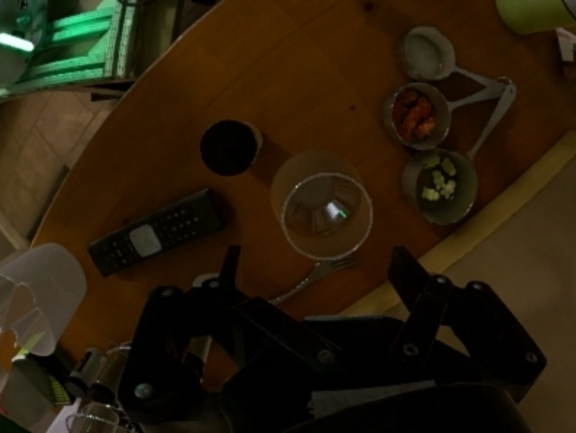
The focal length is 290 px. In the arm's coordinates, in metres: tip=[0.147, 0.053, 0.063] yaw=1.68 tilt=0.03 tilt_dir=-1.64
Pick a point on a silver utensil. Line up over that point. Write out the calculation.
Silver utensil: at (318, 268)
Where the gripper would land: (299, 191)
Gap right in the image ≈ 0.028 m
Gap up in the image ≈ -0.096 m
Image right, in the arm's axes = (cos(yaw), sin(yaw)) = (cos(1.68), sin(1.68)) = (-0.109, 0.994)
Image up, in the arm's axes = (-sin(yaw), cos(yaw)) = (-0.994, -0.109)
Move = gap right × image right + gap up × image up = 0.028 × (-0.109, 0.994) + (-0.096) × (-0.994, -0.109) = (0.092, 0.038) m
Target = tip + move = (0.147, 0.053) + (0.092, 0.038) = (0.239, 0.091) m
Length of the move = √(0.092² + 0.038²) = 0.100 m
Already lined up (within 0.02 m)? 0.100 ≥ 0.02, so no
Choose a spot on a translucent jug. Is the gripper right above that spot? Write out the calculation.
Translucent jug: at (22, 302)
Where the gripper would land: (299, 191)
Gap right in the image ≈ -0.407 m
Gap up in the image ≈ -0.135 m
Image right, in the arm's axes = (cos(yaw), sin(yaw)) = (cos(1.68), sin(1.68)) = (-0.109, 0.994)
Image up, in the arm's axes = (-sin(yaw), cos(yaw)) = (-0.994, -0.109)
Move = gap right × image right + gap up × image up = -0.407 × (-0.109, 0.994) + (-0.135) × (-0.994, -0.109) = (0.179, -0.390) m
Target = tip + move = (0.147, 0.053) + (0.179, -0.390) = (0.326, -0.337) m
Length of the move = √(0.179² + (-0.390)²) = 0.429 m
Lined up (within 0.02 m)? 0.429 ≥ 0.02, so no
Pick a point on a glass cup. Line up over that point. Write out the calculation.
Glass cup: at (322, 214)
Where the gripper would land: (299, 191)
Gap right in the image ≈ 0.026 m
Gap up in the image ≈ -0.023 m
Image right, in the arm's axes = (cos(yaw), sin(yaw)) = (cos(1.68), sin(1.68)) = (-0.109, 0.994)
Image up, in the arm's axes = (-sin(yaw), cos(yaw)) = (-0.994, -0.109)
Move = gap right × image right + gap up × image up = 0.026 × (-0.109, 0.994) + (-0.023) × (-0.994, -0.109) = (0.020, 0.028) m
Target = tip + move = (0.147, 0.053) + (0.020, 0.028) = (0.167, 0.081) m
Length of the move = √(0.020² + 0.028²) = 0.034 m
Already lined up (within 0.02 m)? 0.034 ≥ 0.02, so no
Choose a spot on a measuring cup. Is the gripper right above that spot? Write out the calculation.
Measuring cup: at (469, 185)
Where the gripper would land: (299, 191)
Gap right in the image ≈ 0.197 m
Gap up in the image ≈ 0.028 m
Image right, in the arm's axes = (cos(yaw), sin(yaw)) = (cos(1.68), sin(1.68)) = (-0.109, 0.994)
Image up, in the arm's axes = (-sin(yaw), cos(yaw)) = (-0.994, -0.109)
Move = gap right × image right + gap up × image up = 0.197 × (-0.109, 0.994) + 0.028 × (-0.994, -0.109) = (-0.049, 0.193) m
Target = tip + move = (0.147, 0.053) + (-0.049, 0.193) = (0.098, 0.246) m
Length of the move = √((-0.049)² + 0.193²) = 0.199 m
Lined up (within 0.02 m)? 0.199 ≥ 0.02, so no
